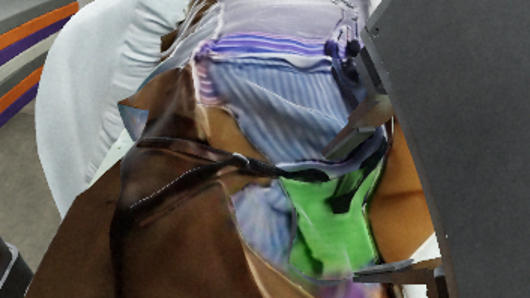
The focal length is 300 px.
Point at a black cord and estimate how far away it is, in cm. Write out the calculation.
Location: (173, 145)
Edge pixels: (142, 139), (232, 155)
Apparent span = √((232 - 142)² + (155 - 139)²) = 91 px
Actual span ≈ 6.3 cm
Depth = focal length × actual span / apparent span = 300 × 6.3 / 91 = 20.8 cm
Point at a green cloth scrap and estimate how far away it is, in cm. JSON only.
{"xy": [329, 256], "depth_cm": 17.8}
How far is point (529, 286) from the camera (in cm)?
5.7
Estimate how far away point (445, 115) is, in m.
0.10
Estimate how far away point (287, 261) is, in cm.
17.4
